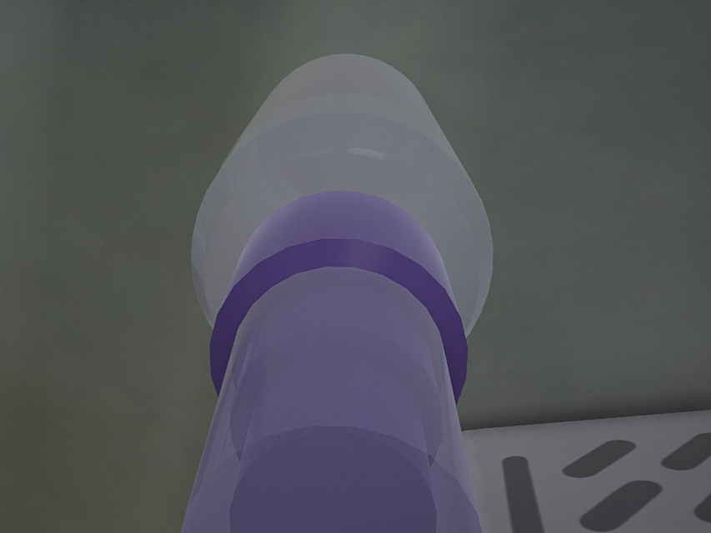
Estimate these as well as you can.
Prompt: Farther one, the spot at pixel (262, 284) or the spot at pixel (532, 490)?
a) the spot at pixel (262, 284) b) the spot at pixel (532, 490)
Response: b)

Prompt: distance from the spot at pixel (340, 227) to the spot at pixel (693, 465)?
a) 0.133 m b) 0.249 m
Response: a)

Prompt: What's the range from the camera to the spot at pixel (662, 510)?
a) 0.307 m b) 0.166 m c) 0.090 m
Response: b)

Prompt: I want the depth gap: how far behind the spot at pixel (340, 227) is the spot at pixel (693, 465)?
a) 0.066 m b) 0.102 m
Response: b)

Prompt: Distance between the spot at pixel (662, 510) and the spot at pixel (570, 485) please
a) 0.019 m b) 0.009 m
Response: a)

